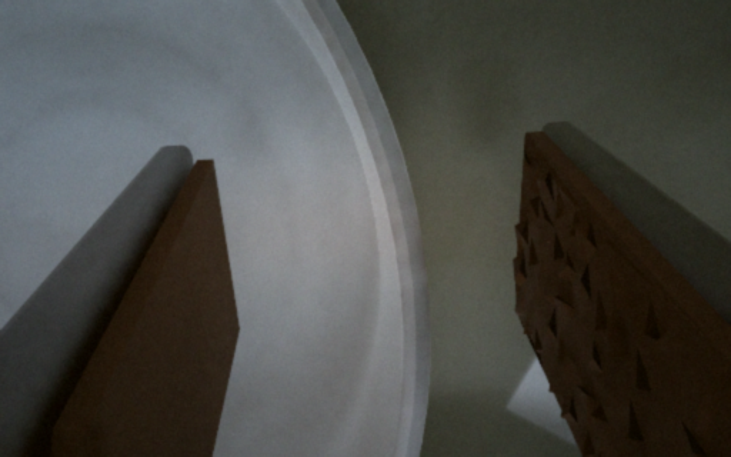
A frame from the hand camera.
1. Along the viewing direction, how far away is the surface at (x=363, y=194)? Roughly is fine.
5 in
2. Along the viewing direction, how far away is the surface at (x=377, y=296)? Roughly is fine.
4 in
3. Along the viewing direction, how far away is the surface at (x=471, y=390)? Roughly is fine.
6 in
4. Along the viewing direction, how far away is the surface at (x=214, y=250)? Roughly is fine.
3 in
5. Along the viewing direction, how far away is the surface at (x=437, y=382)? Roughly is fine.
6 in
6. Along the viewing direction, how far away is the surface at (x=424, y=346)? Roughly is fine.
3 in
